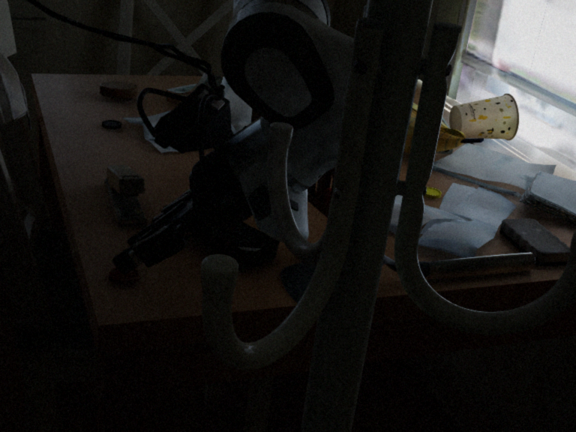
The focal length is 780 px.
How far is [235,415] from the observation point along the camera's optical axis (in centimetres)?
181.7

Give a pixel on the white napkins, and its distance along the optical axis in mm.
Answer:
[514,175], 1301 mm

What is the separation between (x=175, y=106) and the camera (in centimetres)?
146.3

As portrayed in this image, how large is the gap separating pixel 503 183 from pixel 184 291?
0.651 m

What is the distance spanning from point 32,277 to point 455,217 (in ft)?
2.087

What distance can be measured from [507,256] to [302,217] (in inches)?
13.56

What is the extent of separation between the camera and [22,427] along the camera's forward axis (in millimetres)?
1700

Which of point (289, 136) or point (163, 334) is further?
point (163, 334)

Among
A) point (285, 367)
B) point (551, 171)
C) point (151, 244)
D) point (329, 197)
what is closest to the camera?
point (151, 244)

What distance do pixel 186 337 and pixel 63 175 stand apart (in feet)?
1.317

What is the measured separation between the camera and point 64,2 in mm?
2139

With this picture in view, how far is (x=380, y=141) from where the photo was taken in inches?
18.57

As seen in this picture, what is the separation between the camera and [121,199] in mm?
1041

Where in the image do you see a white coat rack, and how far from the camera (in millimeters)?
(344, 306), 521 millimeters

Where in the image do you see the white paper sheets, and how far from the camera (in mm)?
(483, 201), 1207 mm

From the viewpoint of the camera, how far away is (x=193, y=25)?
2293mm

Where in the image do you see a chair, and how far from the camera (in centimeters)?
(212, 20), 216.2 centimeters

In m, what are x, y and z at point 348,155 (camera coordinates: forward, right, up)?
(0.463, 0.036, 0.036)

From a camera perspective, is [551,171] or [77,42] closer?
[551,171]

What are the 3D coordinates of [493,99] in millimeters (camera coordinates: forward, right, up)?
(1471, 389, 220)

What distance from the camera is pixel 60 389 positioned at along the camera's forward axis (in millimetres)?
1820
